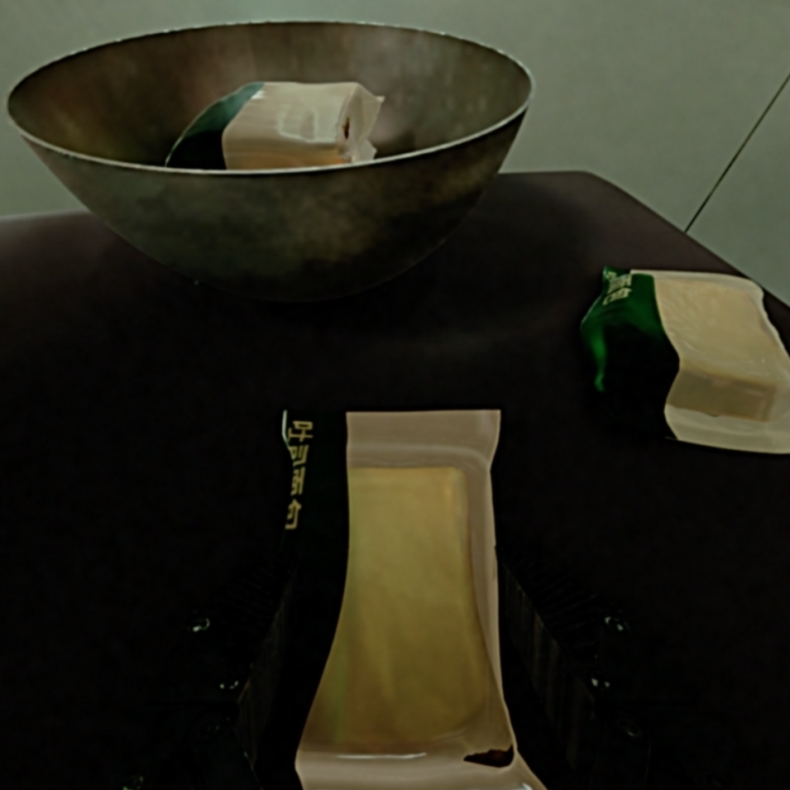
gripper to the dark metal bowl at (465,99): go left or go right? right
how far ahead of the gripper tips is the dark metal bowl along its axis
(Unit: cm) Number only. 15.7
